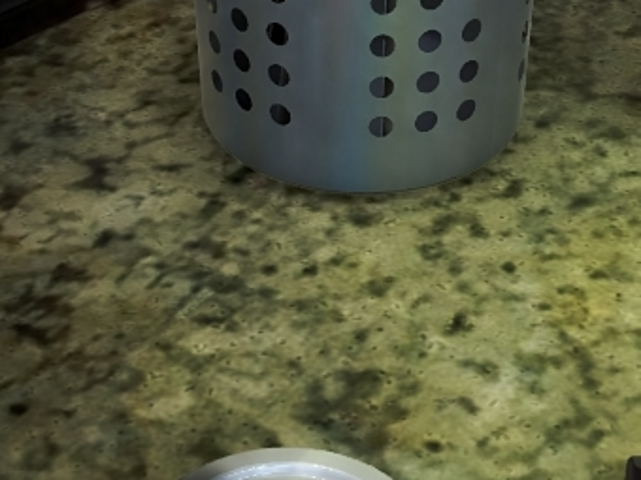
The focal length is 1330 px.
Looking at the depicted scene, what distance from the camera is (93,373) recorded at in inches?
15.32

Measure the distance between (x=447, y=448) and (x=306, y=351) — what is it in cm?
5.6

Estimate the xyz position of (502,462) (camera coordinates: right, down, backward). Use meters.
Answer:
(0.049, 0.061, -0.359)

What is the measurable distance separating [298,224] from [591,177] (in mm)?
105

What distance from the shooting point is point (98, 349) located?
397 millimetres

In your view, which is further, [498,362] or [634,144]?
[634,144]

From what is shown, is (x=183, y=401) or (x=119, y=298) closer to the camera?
(x=183, y=401)

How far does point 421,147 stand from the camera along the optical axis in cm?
44.3

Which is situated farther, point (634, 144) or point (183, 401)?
point (634, 144)

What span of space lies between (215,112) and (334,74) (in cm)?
6.1

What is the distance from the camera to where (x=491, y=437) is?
1.203 feet

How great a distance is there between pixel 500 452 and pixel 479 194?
0.393ft

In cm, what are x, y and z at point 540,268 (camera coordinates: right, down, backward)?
(7.0, 0.9, -42.5)

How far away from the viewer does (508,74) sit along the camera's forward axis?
1.479ft

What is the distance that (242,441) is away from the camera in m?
0.37

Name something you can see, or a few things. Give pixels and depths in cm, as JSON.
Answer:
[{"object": "utensil holder", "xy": [449, 119], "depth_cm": 44.1}]

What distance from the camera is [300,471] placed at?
21.5cm

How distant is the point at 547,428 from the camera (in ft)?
1.21
